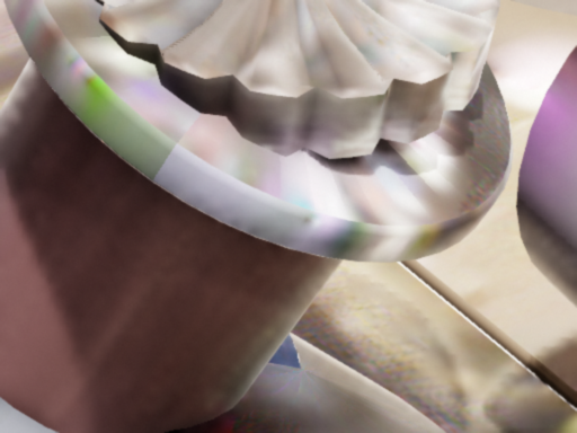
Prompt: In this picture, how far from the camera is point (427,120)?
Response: around 58.6 cm

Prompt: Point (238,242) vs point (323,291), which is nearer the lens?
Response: point (238,242)

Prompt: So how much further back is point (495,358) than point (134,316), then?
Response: around 13.9 cm

